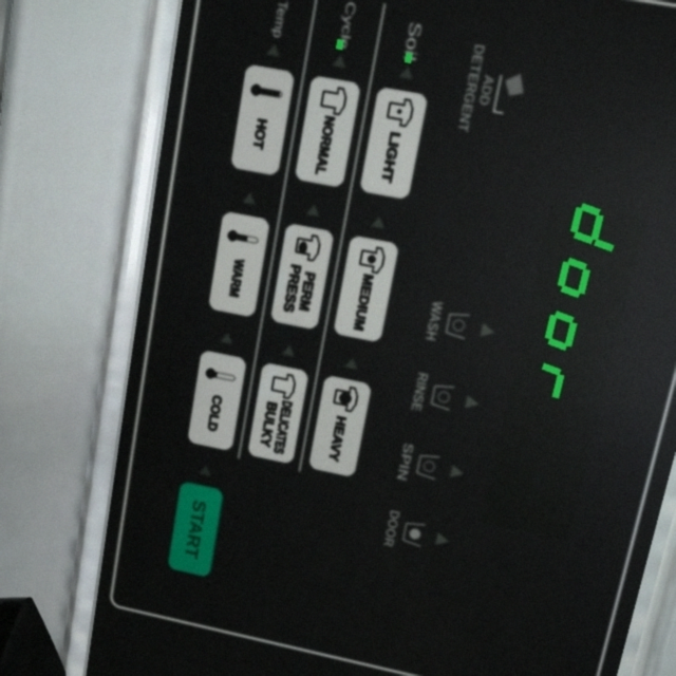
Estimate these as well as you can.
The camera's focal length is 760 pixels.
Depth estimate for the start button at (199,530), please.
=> ~19.4 cm
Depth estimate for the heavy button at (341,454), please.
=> ~18.7 cm
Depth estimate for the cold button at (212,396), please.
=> ~18.9 cm
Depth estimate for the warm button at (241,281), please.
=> ~18.4 cm
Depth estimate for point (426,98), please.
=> ~17.3 cm
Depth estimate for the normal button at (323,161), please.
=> ~17.8 cm
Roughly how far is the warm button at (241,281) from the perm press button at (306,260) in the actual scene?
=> ~1.7 cm
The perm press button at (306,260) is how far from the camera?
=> ~18.1 cm
